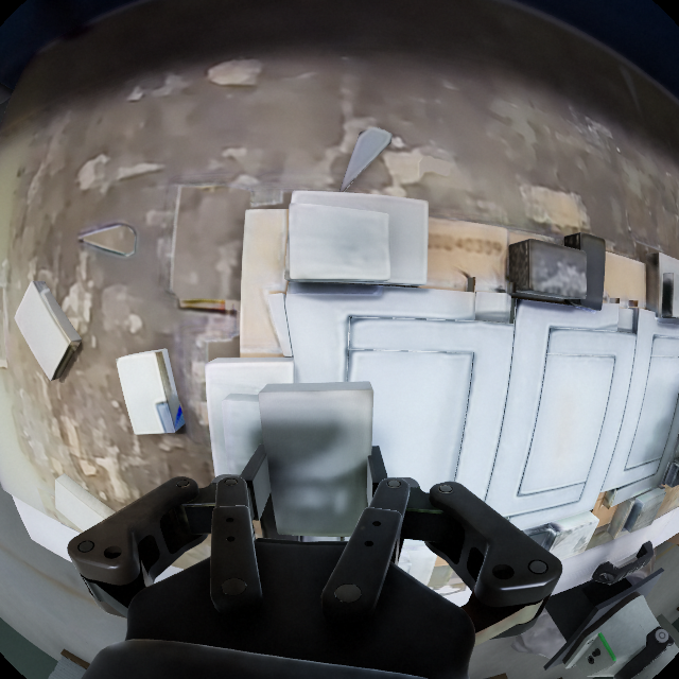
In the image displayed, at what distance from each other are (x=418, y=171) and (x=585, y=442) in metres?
0.254

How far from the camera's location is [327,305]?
185 mm

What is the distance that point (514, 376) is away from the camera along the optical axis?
19.1 centimetres

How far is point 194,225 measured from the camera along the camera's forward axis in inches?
8.12

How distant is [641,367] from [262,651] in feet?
1.069

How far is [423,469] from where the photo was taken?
19.9 centimetres

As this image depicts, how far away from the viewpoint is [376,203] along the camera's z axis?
0.568 feet

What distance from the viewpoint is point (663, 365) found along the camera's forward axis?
19.3 centimetres

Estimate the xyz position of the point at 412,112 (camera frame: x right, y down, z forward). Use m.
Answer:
(0.056, -0.174, 0.197)

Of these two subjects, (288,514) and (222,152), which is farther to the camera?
(222,152)

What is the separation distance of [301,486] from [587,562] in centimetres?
45.6

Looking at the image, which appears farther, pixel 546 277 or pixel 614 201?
pixel 614 201

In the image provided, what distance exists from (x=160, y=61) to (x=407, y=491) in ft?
1.248

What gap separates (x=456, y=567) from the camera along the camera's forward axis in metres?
0.085

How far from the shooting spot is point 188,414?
0.733ft

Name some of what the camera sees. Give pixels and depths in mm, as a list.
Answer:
- small white block [164, 414]: 204 mm
- grey wedge [369, 143]: 196 mm

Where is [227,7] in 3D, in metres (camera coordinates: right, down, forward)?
(-0.111, -0.328, 0.176)

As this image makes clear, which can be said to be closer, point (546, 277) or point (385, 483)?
point (385, 483)
